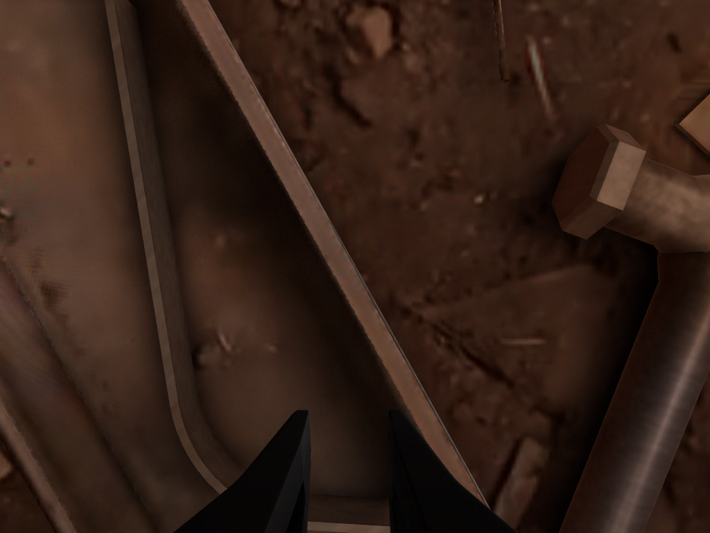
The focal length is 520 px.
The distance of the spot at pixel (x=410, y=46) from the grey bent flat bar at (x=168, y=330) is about 0.135m.
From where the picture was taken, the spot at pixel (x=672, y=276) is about 0.176m away.
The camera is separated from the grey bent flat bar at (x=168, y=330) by 0.173m.
